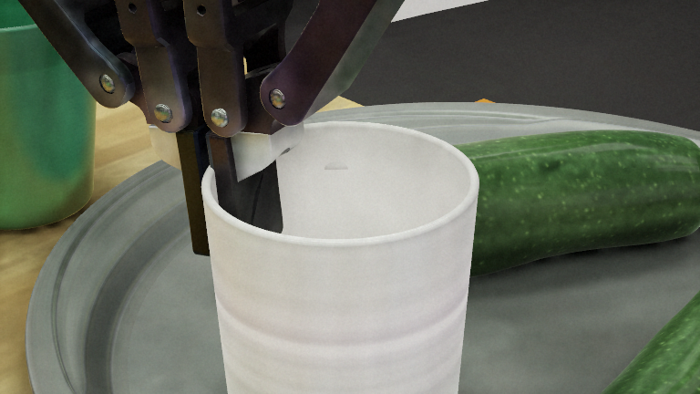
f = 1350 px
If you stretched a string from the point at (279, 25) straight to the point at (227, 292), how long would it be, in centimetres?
7.2cm or so.
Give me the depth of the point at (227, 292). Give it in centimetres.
It's about 34.8cm away.
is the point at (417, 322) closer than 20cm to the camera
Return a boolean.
False
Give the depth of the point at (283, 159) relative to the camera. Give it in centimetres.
Its depth is about 38.5cm.
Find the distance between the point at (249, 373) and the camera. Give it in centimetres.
It's about 35.5cm away.
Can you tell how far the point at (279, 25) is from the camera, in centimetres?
Roughly 35.6cm from the viewpoint.
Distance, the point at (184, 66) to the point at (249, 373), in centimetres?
Best guess: 8.3cm.
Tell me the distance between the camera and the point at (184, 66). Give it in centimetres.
It's 35.4cm away.
